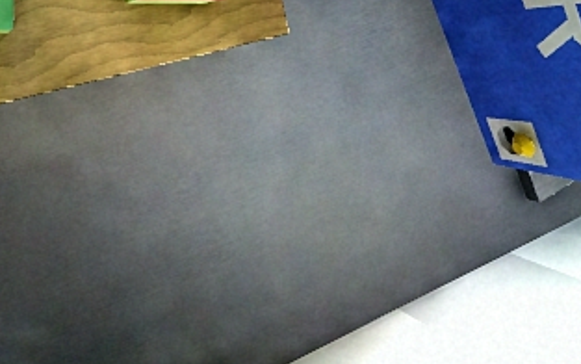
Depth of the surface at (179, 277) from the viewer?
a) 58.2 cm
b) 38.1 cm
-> b
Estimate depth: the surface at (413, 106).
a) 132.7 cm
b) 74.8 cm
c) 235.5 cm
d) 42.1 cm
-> d
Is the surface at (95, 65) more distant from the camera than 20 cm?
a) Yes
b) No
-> a
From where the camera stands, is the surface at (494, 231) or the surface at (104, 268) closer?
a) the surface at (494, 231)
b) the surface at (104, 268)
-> b
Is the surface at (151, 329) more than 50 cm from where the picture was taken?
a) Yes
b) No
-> b
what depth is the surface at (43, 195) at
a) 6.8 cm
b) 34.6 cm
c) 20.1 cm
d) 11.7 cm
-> b
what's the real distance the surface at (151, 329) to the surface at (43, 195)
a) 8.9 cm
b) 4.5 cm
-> a
